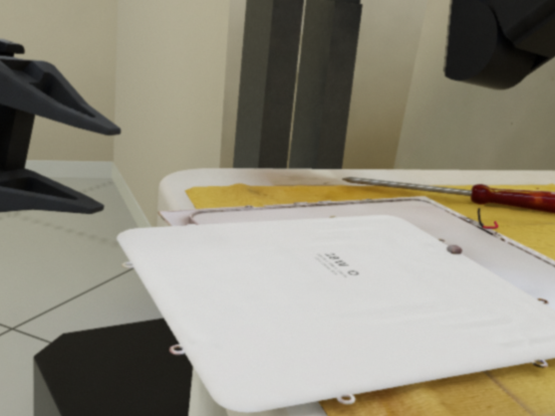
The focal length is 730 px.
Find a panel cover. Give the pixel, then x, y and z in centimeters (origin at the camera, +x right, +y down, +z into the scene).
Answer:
(402, 291), at (6.4, 4.3, 37.3)

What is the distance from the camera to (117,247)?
7.761 ft

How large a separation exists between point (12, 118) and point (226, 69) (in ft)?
3.76

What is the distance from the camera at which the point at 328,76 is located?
101.1 cm

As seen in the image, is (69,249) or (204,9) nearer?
(204,9)

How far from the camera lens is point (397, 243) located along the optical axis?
445 mm

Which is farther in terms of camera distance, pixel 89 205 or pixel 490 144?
pixel 490 144

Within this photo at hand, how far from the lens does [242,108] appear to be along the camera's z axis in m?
1.03

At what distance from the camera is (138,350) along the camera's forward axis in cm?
127.8

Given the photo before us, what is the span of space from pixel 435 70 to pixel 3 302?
1.23 metres

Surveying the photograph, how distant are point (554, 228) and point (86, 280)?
1.75 metres

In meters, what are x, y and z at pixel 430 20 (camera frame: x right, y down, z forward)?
(0.330, -0.403, 1.560)

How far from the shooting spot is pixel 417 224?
50.3 centimetres

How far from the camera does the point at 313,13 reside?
102.9 cm

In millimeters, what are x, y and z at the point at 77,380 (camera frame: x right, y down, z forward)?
(-313, 271, 1172)

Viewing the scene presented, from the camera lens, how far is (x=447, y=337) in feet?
1.09

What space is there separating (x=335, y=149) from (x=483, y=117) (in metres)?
0.46

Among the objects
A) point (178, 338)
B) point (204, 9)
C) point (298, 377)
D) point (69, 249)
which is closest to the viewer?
point (298, 377)
